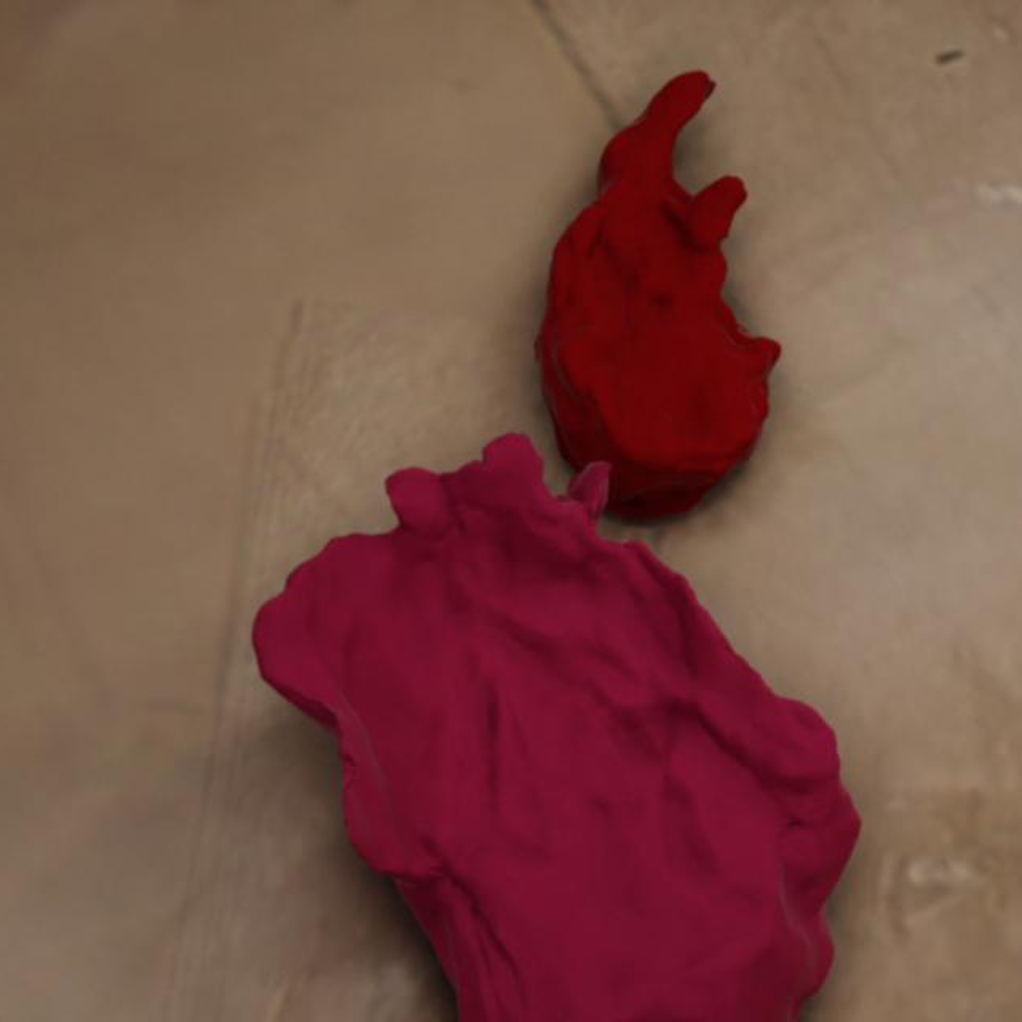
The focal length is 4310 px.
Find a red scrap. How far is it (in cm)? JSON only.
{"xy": [698, 409], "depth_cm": 49.7}
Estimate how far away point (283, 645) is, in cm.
45.5
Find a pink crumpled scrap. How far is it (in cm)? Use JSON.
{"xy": [697, 858], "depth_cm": 45.8}
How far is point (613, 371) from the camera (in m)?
0.496
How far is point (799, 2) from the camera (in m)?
0.539
